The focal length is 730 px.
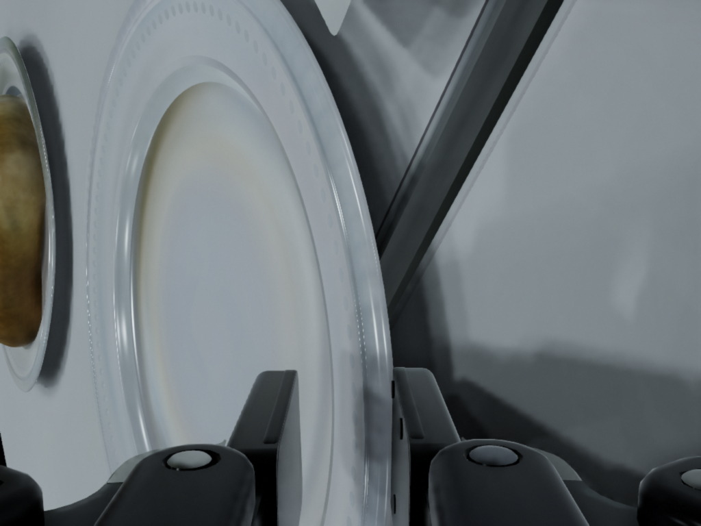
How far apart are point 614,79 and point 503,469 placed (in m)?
0.050

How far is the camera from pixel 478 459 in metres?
0.069

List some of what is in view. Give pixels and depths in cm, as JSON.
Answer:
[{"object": "white plate", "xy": [28, 364], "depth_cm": 38.6}]

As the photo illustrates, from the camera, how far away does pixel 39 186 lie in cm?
35.2

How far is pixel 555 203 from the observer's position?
9.8 centimetres

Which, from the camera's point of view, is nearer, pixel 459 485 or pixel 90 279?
pixel 459 485

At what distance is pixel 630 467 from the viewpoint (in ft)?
0.298

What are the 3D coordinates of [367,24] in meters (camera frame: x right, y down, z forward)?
(0.003, -0.043, 0.131)

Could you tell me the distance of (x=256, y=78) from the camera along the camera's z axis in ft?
0.490

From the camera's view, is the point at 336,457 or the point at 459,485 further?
the point at 336,457

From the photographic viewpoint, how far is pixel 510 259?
0.347ft

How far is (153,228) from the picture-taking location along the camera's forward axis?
0.230m

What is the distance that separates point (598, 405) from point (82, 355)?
279 millimetres

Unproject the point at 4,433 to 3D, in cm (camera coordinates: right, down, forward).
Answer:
(-26.0, 12.8, 54.9)

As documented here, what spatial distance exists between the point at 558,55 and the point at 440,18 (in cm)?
2.6

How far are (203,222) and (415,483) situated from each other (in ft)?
0.431

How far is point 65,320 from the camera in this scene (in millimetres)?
352

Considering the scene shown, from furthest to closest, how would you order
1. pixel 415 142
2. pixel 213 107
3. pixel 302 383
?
pixel 213 107
pixel 302 383
pixel 415 142
